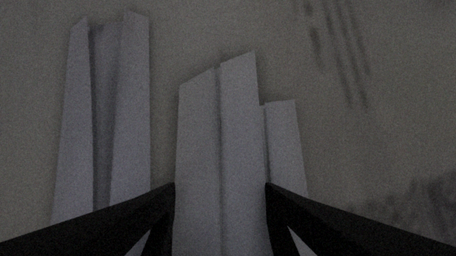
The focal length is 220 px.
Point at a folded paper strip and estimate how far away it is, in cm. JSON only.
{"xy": [228, 128], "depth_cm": 11.3}
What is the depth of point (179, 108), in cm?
11.9
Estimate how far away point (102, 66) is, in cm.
12.6
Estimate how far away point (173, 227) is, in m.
0.104
